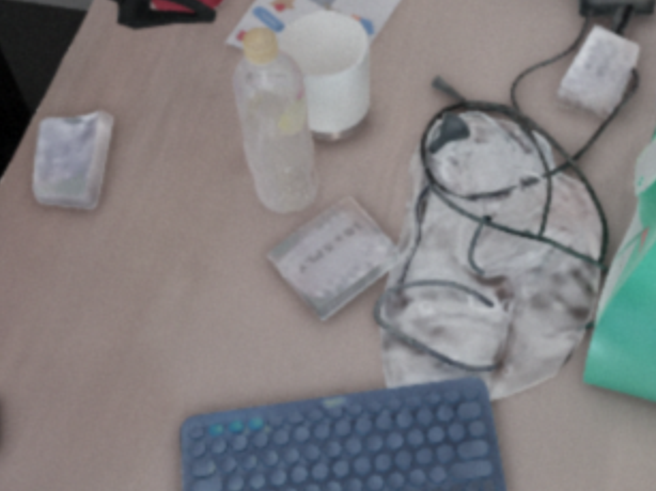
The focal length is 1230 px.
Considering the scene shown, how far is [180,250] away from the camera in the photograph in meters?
1.21

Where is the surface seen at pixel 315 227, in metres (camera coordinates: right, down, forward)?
(-0.012, -0.018, 1.198)

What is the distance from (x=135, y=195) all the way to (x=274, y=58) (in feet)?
0.88

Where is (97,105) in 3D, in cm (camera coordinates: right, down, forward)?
(-24.3, -14.8, 132.6)

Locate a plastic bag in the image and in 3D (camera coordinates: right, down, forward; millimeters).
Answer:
(535, 310), at (189, 60, 1112)

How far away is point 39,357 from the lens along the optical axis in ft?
3.81

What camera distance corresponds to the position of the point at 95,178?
125.6 centimetres

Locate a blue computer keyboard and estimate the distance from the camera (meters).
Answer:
(355, 485), 1.050 meters

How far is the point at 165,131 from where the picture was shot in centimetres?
129.9

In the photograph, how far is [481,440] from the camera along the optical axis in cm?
105.9

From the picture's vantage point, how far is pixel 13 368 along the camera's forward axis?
3.802ft

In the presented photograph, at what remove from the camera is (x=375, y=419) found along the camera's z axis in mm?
1080

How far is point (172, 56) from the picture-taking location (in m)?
1.36

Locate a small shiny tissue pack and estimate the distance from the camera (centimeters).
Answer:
[67,180], 125.1 centimeters
